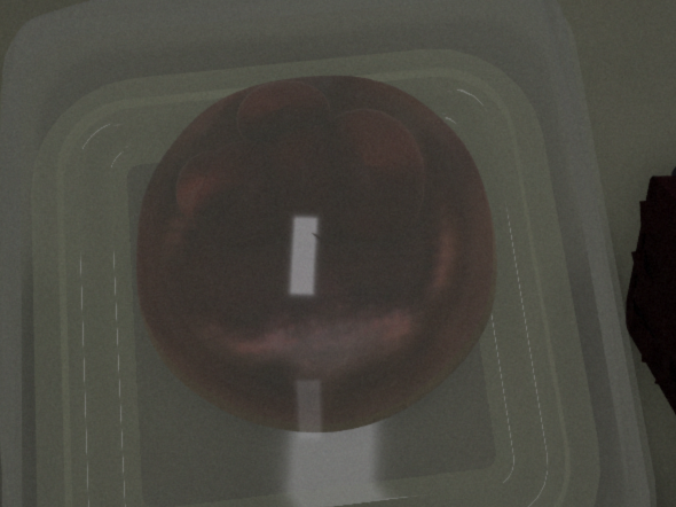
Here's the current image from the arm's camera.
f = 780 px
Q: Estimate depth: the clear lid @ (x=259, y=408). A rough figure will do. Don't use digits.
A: six centimetres
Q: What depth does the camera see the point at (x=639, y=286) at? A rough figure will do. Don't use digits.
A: seven centimetres
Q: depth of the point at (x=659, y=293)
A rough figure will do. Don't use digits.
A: seven centimetres
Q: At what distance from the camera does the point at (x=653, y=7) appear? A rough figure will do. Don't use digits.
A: eleven centimetres
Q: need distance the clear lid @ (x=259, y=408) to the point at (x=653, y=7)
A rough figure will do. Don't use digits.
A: nine centimetres
